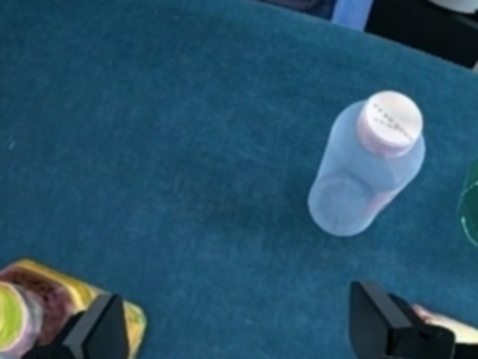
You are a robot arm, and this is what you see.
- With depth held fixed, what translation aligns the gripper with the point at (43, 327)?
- 93mm to the left, 36mm down
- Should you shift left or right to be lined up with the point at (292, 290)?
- right
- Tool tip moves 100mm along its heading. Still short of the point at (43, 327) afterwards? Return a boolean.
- false
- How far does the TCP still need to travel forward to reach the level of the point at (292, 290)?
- 222mm
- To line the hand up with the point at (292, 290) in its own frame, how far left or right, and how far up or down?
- 46mm to the right, 77mm down
